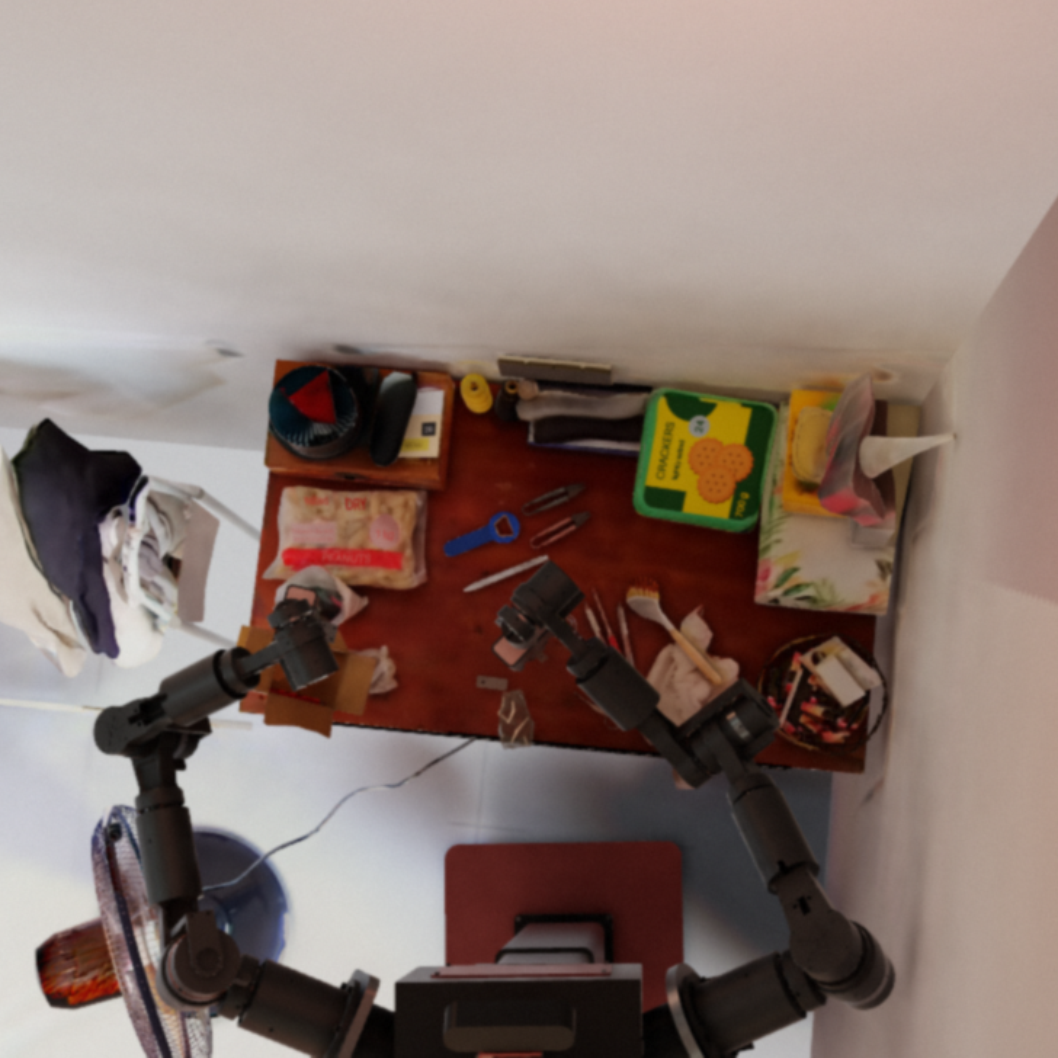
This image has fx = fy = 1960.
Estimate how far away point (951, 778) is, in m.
2.351
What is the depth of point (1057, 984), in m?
1.653
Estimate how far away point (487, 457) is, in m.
3.106
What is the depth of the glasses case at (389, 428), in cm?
303.1
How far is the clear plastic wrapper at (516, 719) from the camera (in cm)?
300.8
